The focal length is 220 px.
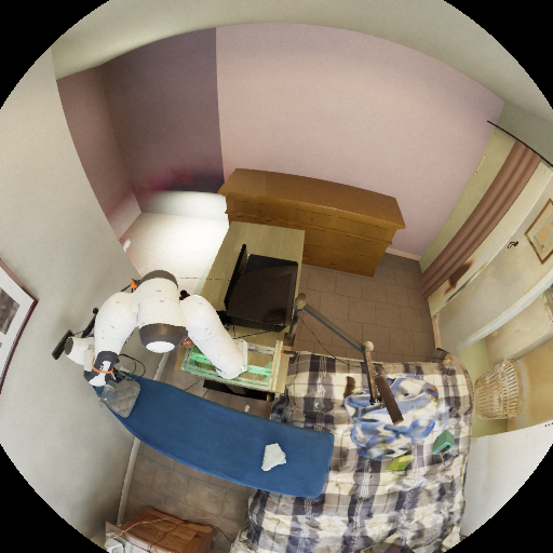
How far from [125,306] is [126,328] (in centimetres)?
5.9

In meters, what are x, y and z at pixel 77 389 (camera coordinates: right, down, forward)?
(-1.092, 0.619, 0.757)

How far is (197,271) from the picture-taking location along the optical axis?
244.1cm

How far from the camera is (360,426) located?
94.6 cm

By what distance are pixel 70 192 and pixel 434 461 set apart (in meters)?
2.385

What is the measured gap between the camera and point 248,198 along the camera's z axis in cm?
198.5

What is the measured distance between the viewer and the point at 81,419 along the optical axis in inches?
29.18

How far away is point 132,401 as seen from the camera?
816mm

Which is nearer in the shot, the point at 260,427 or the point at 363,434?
the point at 260,427

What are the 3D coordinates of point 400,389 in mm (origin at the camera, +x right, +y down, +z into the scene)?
(732, 668, 1060)

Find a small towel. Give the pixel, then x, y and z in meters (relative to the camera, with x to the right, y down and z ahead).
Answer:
(271, 457), at (-0.020, 0.762, 0.721)

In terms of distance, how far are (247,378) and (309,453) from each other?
1.609 feet

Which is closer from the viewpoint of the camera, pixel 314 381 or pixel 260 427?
pixel 260 427

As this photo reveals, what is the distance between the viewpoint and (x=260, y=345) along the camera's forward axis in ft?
3.855

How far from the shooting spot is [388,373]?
3.770 ft

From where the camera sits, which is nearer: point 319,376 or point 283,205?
point 319,376

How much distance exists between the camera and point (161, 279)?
50.5 centimetres

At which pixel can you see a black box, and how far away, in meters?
(254, 291), 1.160 meters

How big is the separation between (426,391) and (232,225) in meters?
1.827
